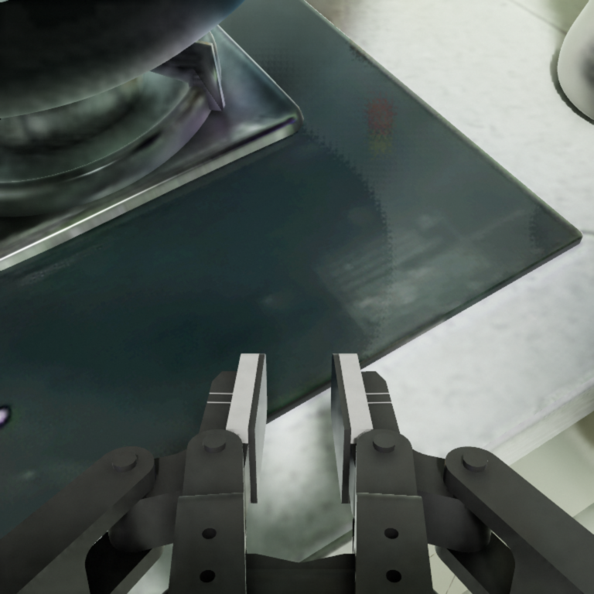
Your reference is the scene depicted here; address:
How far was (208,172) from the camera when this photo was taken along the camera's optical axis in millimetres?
366

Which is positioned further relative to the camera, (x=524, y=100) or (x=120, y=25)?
(x=524, y=100)

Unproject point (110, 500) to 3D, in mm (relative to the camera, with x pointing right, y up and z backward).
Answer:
(-36, -39, -126)

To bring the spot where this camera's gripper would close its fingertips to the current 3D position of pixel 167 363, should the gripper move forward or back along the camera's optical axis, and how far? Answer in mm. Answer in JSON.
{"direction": "forward", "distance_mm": 118}

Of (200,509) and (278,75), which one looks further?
(278,75)

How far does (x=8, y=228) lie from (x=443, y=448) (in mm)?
254

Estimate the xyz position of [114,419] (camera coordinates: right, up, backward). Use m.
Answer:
(-0.080, -0.053, -0.282)

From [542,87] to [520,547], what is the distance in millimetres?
345

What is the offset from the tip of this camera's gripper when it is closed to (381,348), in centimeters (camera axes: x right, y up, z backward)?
(3.8, 0.4, -11.3)

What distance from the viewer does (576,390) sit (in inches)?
10.94

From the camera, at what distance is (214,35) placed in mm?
441

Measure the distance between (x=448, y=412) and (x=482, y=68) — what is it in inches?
9.53

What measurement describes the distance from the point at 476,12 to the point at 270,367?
30.8 centimetres

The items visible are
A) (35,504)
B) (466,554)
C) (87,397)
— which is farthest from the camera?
(87,397)

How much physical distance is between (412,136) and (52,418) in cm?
24.3

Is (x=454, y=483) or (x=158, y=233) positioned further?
(x=158, y=233)

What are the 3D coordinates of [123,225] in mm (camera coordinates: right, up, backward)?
(-94, 39, -350)

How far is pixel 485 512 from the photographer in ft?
0.41

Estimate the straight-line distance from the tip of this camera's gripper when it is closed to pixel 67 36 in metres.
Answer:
0.13

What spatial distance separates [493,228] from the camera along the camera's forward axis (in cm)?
32.7

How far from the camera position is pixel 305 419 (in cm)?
28.0

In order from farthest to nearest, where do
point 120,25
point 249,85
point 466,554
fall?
point 249,85
point 120,25
point 466,554

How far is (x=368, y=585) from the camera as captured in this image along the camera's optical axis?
0.10 m

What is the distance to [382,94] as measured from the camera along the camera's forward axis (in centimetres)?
39.6

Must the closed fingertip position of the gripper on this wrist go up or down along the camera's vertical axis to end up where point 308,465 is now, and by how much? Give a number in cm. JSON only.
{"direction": "down", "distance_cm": 4.3}

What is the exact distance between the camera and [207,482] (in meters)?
0.13

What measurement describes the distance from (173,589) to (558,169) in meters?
0.32
